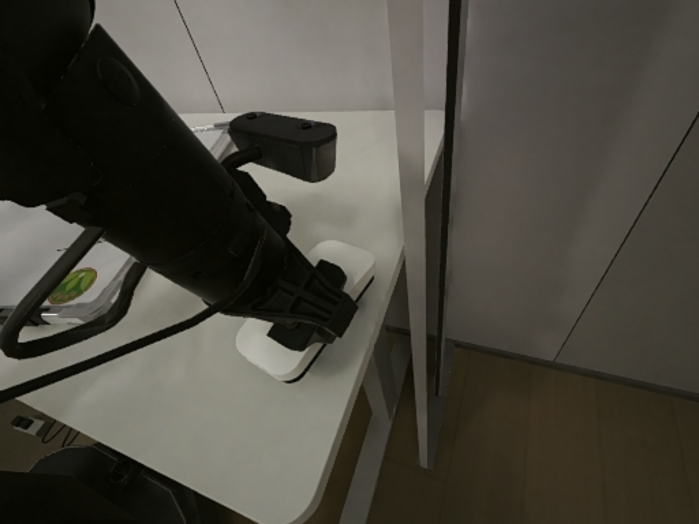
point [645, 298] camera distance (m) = 0.71
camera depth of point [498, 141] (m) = 0.57
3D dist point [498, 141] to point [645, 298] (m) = 0.48
